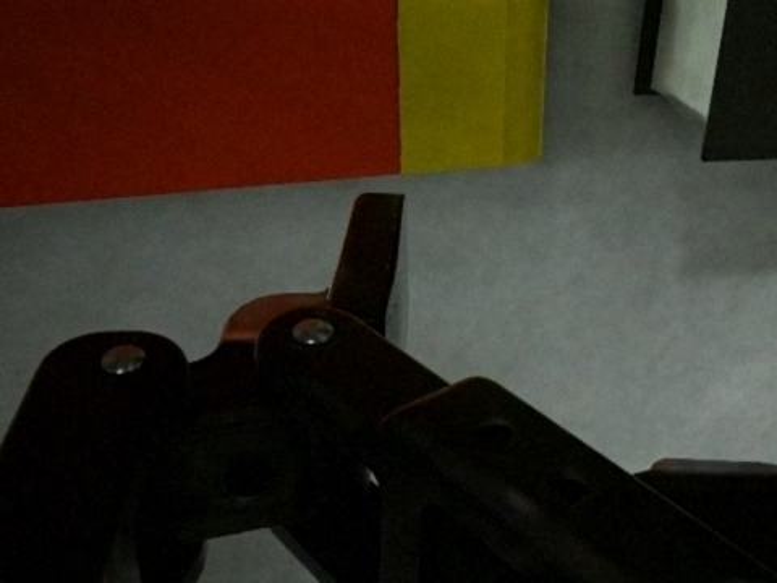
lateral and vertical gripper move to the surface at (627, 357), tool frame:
0.9 cm right and 10.4 cm down
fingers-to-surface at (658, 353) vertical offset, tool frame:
10.5 cm down
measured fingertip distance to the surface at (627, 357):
16.0 cm
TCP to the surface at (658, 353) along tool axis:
12.4 cm
